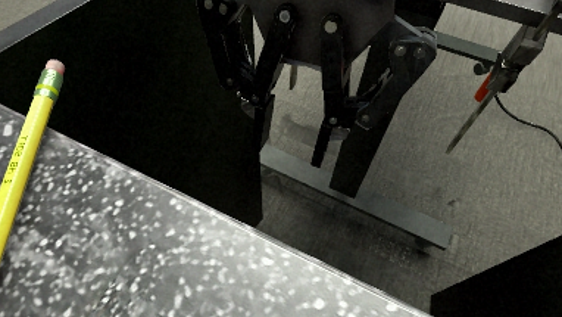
(1) camera to pixel 105,55 distance pls
Roughly is fine.
Solution: Its depth is about 0.28m.
(2) Tell me the distance from the viewpoint to pixel 548,115. Roughly is fine.
Solution: Around 1.28m.
(3) Which is more close to camera, pixel 412,267 or pixel 478,300?
Solution: Going with pixel 478,300.
(4) Where along the depth axis is pixel 464,226, counting from the camera? Roughly is fine.
Solution: Looks like 1.04m.
(5) What's the depth of pixel 383,255 in this frame? Roughly is fine.
Solution: Somewhere near 0.98m.
